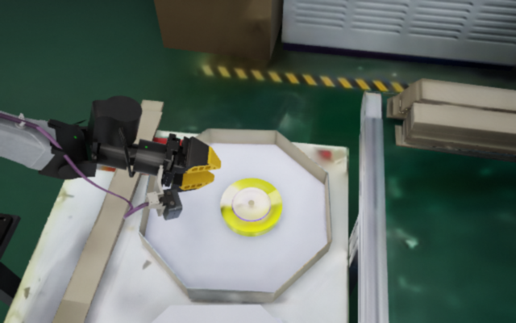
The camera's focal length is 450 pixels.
The yellow tape roll located at 238,207 — how wide is it in reality?
I'd estimate 12.2cm.

distance from the yellow tape roll located at 238,207 to the long beige strip located at 104,228?
26.1cm or so.

Give me the range from the camera to the yellow tape roll located at 238,207.
Around 89.5cm.

